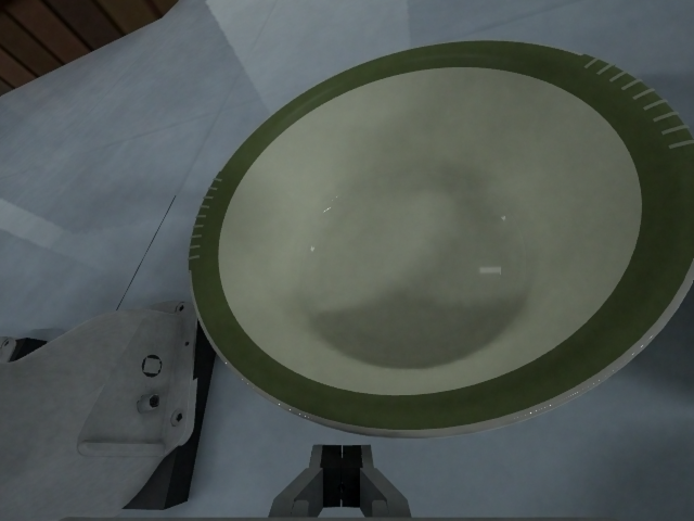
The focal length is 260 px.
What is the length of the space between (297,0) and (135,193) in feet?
3.044

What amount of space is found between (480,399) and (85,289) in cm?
66.2

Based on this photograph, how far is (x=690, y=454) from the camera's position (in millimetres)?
177

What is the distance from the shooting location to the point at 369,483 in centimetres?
10.9

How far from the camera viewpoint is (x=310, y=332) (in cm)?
26.5

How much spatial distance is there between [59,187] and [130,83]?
63.9 centimetres

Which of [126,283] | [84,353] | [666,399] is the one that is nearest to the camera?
[666,399]

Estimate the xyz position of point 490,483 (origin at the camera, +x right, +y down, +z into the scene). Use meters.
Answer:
(0.111, 0.172, 0.199)

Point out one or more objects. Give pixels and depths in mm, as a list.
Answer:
- green edged basin [362, 195]: 379 mm

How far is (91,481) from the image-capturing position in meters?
0.214

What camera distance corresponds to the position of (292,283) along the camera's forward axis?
31.4 cm

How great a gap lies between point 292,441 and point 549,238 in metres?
0.309

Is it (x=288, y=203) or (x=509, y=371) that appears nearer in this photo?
(x=509, y=371)

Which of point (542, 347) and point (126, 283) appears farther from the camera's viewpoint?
point (126, 283)

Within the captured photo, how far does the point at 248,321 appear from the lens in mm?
202

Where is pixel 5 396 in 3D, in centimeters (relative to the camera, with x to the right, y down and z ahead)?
(-24.4, 9.7, 18.5)

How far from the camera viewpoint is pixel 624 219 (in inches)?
6.09

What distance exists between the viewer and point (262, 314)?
0.228 meters
